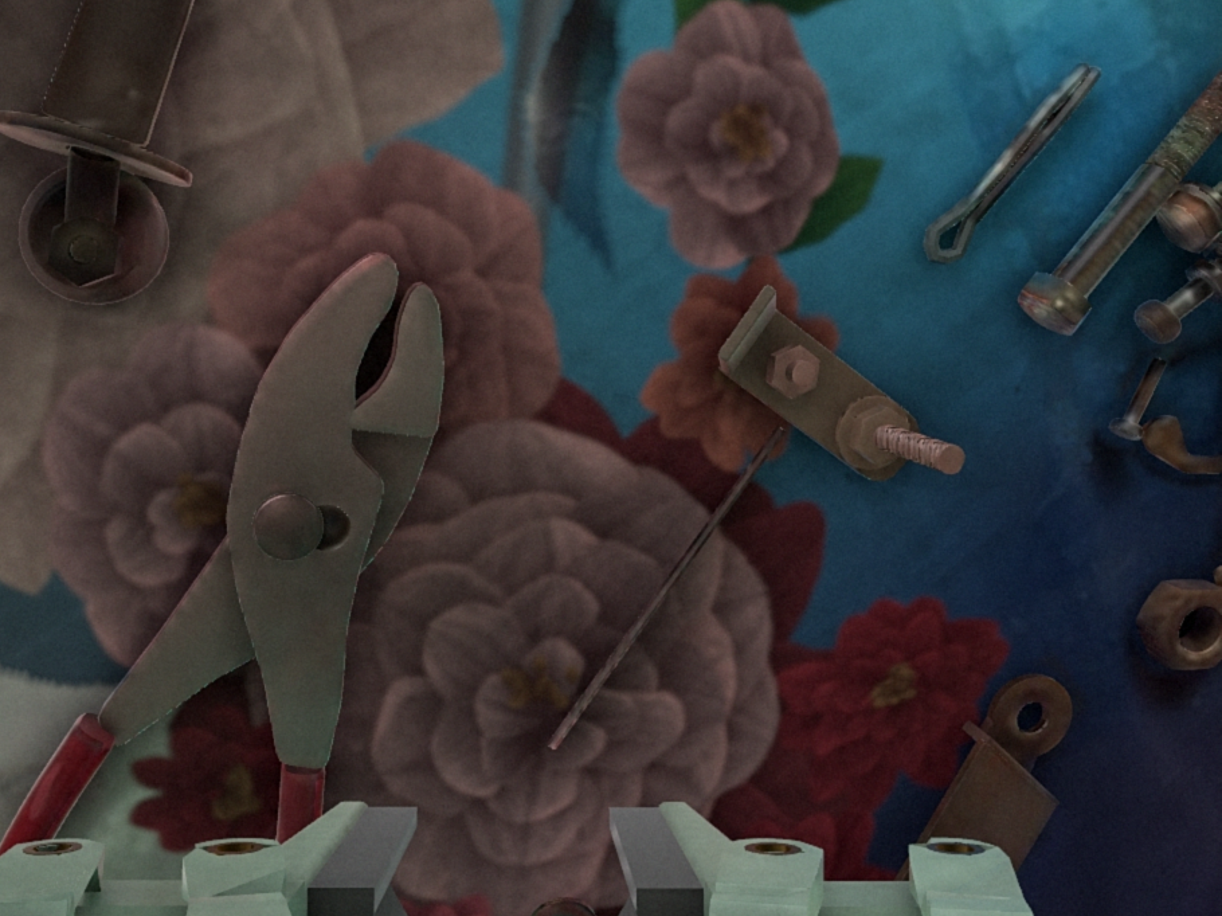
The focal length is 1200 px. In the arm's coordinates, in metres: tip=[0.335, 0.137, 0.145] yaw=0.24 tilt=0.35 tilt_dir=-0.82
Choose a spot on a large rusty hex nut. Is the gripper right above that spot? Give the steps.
Large rusty hex nut: at (1170, 603)
Going straight down, the gripper lands at: (471, 736)
Offset right in the picture ≈ 0.142 m
Offset up in the picture ≈ 0.022 m
Picture right, in the arm's axes = (cos(yaw), sin(yaw)) = (cos(0.24), sin(0.24)) = (0.971, 0.238)
Picture up, in the arm's axes = (-sin(yaw), cos(yaw)) = (-0.238, 0.971)
Move = offset right × picture right + offset up × picture up = 0.142 × (0.971, 0.238) + 0.022 × (-0.238, 0.971) = (0.133, 0.055) m
Target = tip + move = (0.335, 0.137) + (0.133, 0.055) = (0.468, 0.192) m
Distance to move = √(0.133² + 0.055²) = 0.144 m
Lined up (within 0.02 m)? 0.144 ≥ 0.02, so no
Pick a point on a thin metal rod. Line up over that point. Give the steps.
Thin metal rod: at (592, 688)
Going straight down, the gripper lands at: (471, 736)
Offset right in the picture ≈ 0.023 m
Offset up in the picture ≈ 0.010 m
Picture right, in the arm's axes = (cos(yaw), sin(yaw)) = (cos(0.24), sin(0.24)) = (0.971, 0.238)
Picture up, in the arm's axes = (-sin(yaw), cos(yaw)) = (-0.238, 0.971)
Move = offset right × picture right + offset up × picture up = 0.023 × (0.971, 0.238) + 0.010 × (-0.238, 0.971) = (0.020, 0.015) m
Target = tip + move = (0.335, 0.137) + (0.020, 0.015) = (0.355, 0.152) m
Distance to move = √(0.020² + 0.015²) = 0.025 m
Lined up before the move (within 0.02 m)? 0.025 ≥ 0.02, so no
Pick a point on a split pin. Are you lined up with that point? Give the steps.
Split pin: at (1002, 179)
Going straight down, the gripper lands at: (471, 736)
Offset right in the picture ≈ 0.100 m
Offset up in the picture ≈ 0.105 m
Picture right, in the arm's axes = (cos(yaw), sin(yaw)) = (cos(0.24), sin(0.24)) = (0.971, 0.238)
Picture up, in the arm's axes = (-sin(yaw), cos(yaw)) = (-0.238, 0.971)
Move = offset right × picture right + offset up × picture up = 0.100 × (0.971, 0.238) + 0.105 × (-0.238, 0.971) = (0.072, 0.126) m
Target = tip + move = (0.335, 0.137) + (0.072, 0.126) = (0.407, 0.263) m
Distance to move = √(0.072² + 0.126²) = 0.145 m
Lined up (within 0.02 m)? 0.145 ≥ 0.02, so no
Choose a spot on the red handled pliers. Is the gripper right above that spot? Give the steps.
Red handled pliers: at (344, 481)
Going straight down, the gripper lands at: (471, 736)
Offset right in the picture ≈ -0.023 m
Offset up in the picture ≈ 0.053 m
Picture right, in the arm's axes = (cos(yaw), sin(yaw)) = (cos(0.24), sin(0.24)) = (0.971, 0.238)
Picture up, in the arm's axes = (-sin(yaw), cos(yaw)) = (-0.238, 0.971)
Move = offset right × picture right + offset up × picture up = -0.023 × (0.971, 0.238) + 0.053 × (-0.238, 0.971) = (-0.035, 0.046) m
Target = tip + move = (0.335, 0.137) + (-0.035, 0.046) = (0.300, 0.183) m
Distance to move = √((-0.035)² + 0.046²) = 0.058 m
Lined up (within 0.02 m)? 0.058 ≥ 0.02, so no
